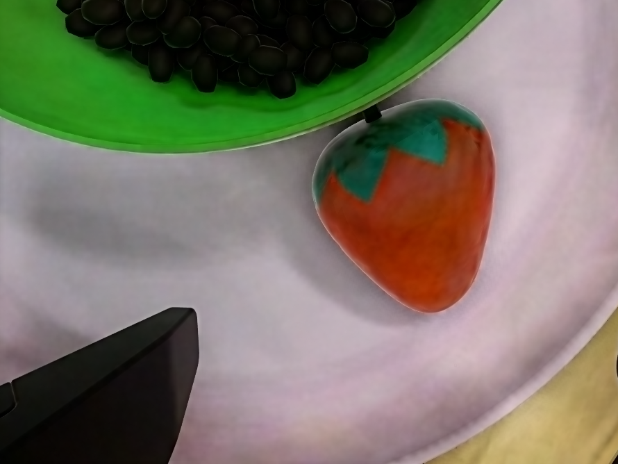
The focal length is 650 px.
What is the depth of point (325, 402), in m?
0.178
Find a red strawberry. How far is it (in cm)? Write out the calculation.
Location: (399, 183)
Opposite edges: (353, 262), (487, 128)
Size in the image = √((487 - 353)² + (262 - 128)²) = 190 px
Physical size ≈ 4.3 cm
Depth = focal length · physical size / size in the image = 650 · 4.3 / 190 = 14.7 cm
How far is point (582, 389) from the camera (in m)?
0.178
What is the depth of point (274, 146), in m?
0.184
